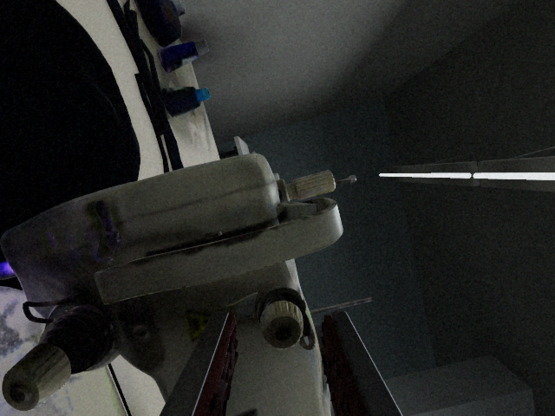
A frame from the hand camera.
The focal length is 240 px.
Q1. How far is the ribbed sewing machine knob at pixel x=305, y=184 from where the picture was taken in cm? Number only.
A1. 13.8

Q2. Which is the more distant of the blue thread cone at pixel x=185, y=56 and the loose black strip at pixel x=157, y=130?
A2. blue thread cone

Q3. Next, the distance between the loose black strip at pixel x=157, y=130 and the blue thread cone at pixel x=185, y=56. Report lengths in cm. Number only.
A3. 27.1

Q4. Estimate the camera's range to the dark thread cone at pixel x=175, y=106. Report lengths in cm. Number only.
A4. 58.8

